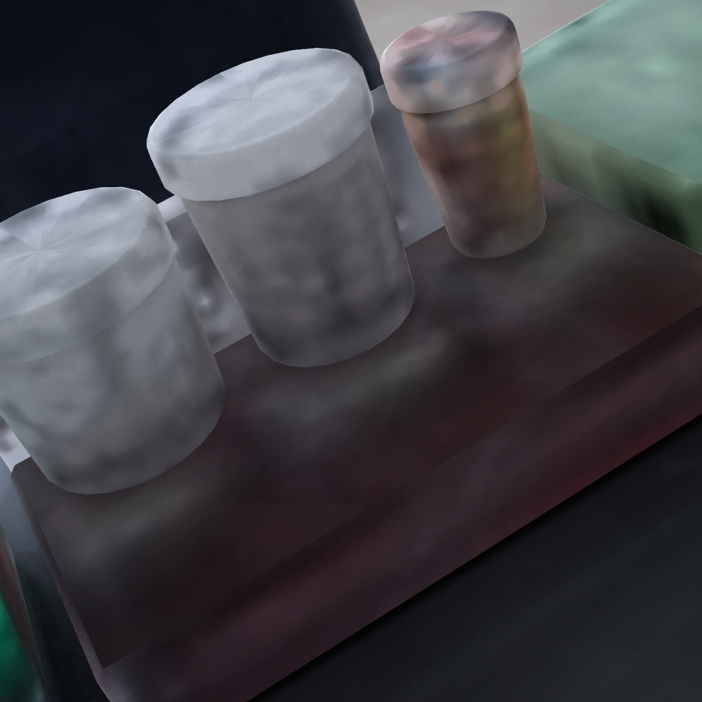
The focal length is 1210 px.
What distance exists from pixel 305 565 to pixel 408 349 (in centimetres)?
6.2

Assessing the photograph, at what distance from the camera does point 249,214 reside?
245 mm

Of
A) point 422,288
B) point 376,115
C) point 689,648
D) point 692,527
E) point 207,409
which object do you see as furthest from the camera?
point 376,115

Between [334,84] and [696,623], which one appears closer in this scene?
[696,623]

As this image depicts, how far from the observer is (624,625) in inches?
8.73

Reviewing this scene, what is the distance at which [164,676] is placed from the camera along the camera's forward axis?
0.221 meters

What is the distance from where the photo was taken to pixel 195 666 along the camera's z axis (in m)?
0.223

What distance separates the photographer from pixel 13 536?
303 mm

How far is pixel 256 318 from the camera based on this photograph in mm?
268

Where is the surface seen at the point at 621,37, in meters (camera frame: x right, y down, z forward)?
(0.072, -0.084, 0.322)

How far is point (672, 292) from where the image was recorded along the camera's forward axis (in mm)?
252

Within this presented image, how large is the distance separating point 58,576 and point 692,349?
137 millimetres

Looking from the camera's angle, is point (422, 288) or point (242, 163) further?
point (422, 288)

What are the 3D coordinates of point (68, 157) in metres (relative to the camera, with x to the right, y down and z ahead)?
(-0.156, -0.107, 0.668)

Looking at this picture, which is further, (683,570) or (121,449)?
(121,449)

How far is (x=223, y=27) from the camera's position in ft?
2.227

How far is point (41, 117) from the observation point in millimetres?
658

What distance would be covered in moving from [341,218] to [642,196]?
7.2 centimetres

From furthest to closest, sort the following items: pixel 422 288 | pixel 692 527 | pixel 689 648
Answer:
pixel 422 288
pixel 692 527
pixel 689 648

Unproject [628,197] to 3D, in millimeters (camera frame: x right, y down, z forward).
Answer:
(64, -36, 279)

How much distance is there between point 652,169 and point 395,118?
0.259ft

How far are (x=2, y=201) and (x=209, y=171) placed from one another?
0.458 m

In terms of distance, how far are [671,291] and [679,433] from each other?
31 millimetres
